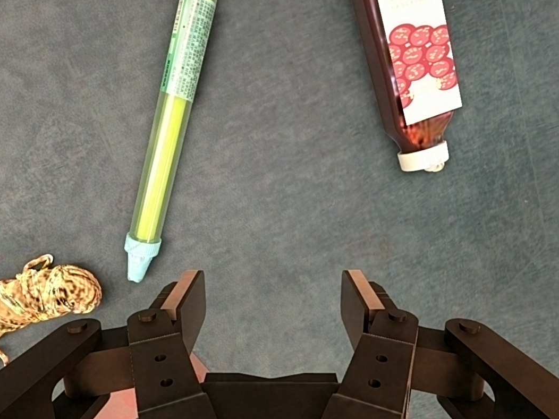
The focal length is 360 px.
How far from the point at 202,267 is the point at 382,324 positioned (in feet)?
0.94

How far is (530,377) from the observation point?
0.08 metres

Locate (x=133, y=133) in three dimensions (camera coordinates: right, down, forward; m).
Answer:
(-0.137, -0.071, 0.340)

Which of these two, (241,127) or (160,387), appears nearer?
(160,387)

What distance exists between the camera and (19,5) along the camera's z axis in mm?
317

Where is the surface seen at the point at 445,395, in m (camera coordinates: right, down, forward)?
(0.047, 0.053, 0.102)

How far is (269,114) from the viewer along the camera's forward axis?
33.9 cm

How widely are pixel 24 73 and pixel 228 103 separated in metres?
0.19

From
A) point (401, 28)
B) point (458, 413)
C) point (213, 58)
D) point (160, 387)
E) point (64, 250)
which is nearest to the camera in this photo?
point (160, 387)

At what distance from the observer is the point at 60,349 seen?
0.296ft

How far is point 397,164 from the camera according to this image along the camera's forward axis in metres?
0.35

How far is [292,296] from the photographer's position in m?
0.38

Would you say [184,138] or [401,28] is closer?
[401,28]

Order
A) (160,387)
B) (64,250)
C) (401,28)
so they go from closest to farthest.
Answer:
1. (160,387)
2. (401,28)
3. (64,250)

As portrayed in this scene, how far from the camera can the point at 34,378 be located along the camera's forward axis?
79mm

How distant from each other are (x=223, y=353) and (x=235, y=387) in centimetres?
33.5

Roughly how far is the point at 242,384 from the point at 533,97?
379 mm

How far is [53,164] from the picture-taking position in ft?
1.13

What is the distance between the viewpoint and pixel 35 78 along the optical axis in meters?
0.33

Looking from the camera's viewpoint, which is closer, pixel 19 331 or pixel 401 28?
pixel 401 28

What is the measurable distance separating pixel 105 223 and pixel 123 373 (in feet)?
0.94

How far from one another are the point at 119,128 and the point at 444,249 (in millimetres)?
336

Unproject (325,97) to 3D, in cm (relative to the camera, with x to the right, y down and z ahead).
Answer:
(4.2, -10.2, 33.7)
